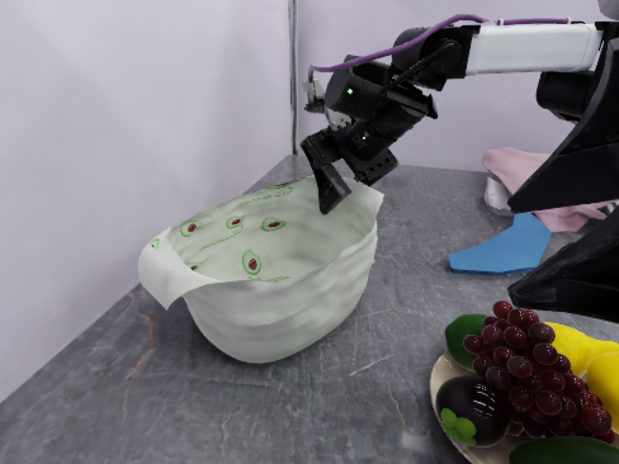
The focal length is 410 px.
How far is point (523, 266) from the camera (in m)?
0.646
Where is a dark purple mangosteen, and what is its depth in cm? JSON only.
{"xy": [473, 401], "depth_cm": 37.3}
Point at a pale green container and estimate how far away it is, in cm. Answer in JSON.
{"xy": [267, 254], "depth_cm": 71.8}
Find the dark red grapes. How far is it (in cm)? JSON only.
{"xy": [552, 406], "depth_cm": 35.4}
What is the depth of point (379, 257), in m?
0.714
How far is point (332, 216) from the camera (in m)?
0.666
